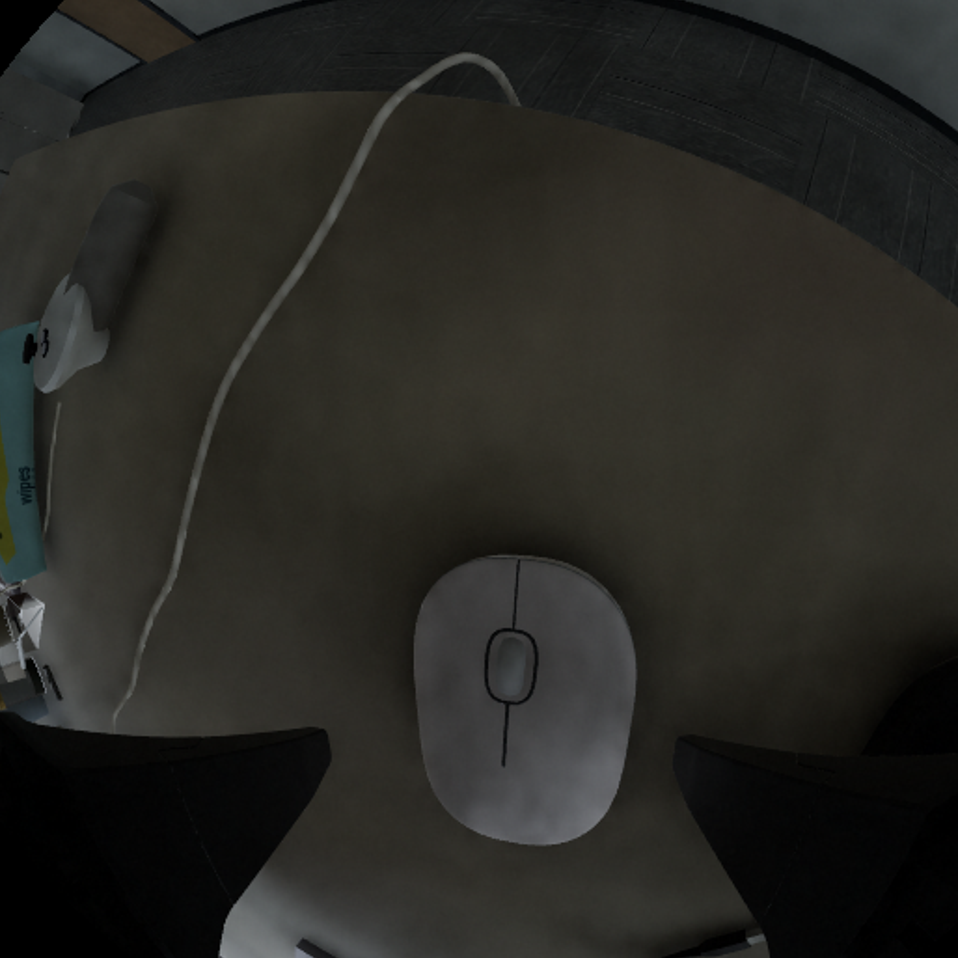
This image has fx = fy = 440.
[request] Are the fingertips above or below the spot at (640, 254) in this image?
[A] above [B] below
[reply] B
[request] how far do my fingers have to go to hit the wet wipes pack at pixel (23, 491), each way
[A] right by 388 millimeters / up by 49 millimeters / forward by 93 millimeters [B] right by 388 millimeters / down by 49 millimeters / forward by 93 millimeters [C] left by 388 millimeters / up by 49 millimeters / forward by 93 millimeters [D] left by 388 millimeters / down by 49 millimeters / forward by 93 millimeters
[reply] C
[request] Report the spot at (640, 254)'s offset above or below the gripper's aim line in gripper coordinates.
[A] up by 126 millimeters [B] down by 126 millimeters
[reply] A
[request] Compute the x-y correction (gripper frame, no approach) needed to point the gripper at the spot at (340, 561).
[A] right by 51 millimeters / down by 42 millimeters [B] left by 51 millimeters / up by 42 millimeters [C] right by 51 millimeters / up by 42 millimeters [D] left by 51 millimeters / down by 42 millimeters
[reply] B
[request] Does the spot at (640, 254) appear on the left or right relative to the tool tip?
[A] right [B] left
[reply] A
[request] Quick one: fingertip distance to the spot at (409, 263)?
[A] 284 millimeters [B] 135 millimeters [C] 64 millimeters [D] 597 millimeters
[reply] B
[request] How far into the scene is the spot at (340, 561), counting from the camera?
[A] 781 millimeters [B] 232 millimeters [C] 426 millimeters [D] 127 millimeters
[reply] D
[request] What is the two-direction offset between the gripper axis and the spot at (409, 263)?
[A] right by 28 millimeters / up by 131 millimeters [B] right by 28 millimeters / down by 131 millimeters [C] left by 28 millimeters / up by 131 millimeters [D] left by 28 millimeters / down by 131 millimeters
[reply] C
